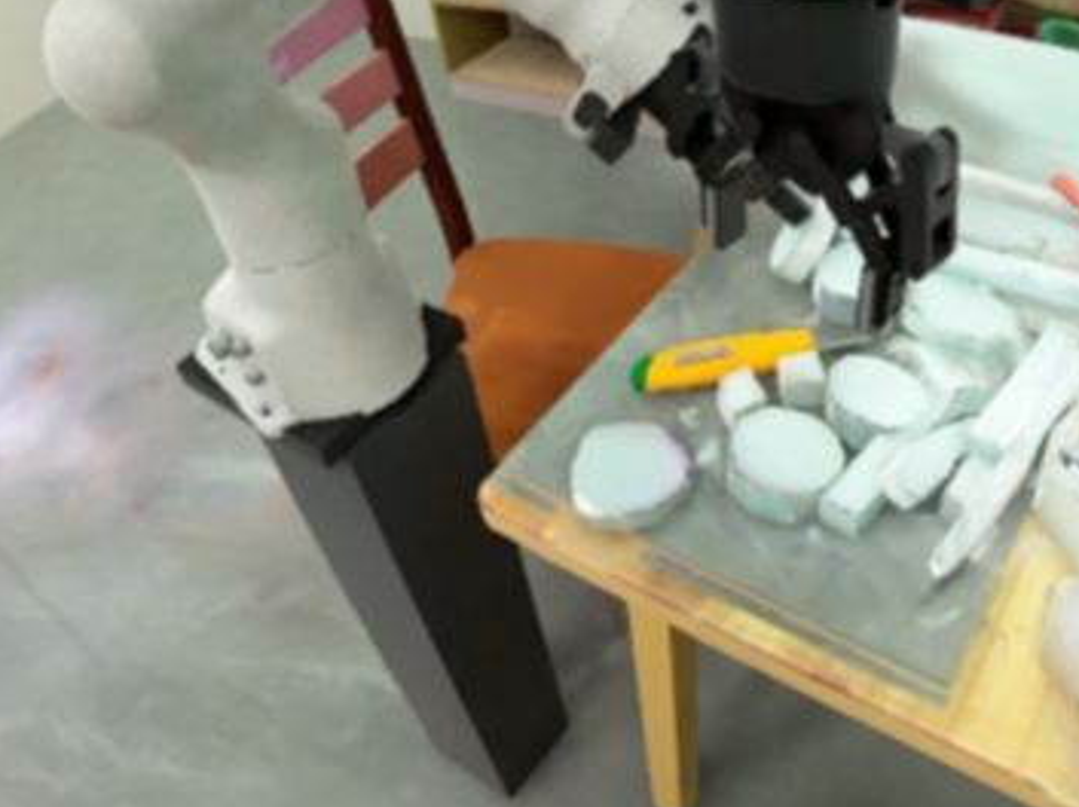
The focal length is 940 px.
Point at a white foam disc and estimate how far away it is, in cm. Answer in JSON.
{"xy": [622, 481], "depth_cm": 63.0}
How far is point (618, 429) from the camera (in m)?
0.665
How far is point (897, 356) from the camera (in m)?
0.704
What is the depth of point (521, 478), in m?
0.680
